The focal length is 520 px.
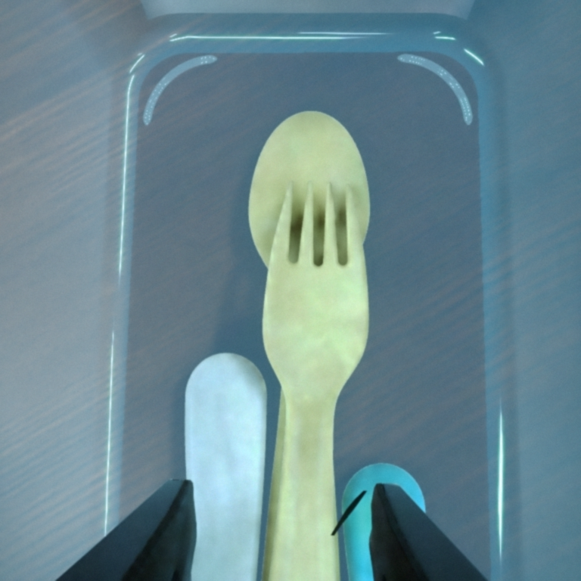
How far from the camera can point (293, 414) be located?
0.129m

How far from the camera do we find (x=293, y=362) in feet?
0.414

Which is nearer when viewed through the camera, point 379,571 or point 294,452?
point 379,571

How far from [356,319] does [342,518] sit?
5.1cm

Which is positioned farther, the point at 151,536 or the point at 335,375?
the point at 335,375

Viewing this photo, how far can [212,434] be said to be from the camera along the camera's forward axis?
0.137 m

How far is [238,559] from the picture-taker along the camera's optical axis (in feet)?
0.434

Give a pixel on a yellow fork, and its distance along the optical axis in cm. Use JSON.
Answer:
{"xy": [332, 316], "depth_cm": 12.4}

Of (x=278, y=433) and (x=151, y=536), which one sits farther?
(x=278, y=433)

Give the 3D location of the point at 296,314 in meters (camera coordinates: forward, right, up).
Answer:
(0.124, 0.001, -0.006)

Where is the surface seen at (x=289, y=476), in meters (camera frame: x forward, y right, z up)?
(0.129, 0.000, -0.046)

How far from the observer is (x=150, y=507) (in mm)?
80

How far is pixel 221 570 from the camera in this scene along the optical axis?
13.2cm

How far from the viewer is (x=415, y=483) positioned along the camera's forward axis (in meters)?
0.139

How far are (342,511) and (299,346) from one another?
5.0 cm

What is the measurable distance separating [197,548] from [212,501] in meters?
0.012

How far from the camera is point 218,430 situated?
5.41 inches
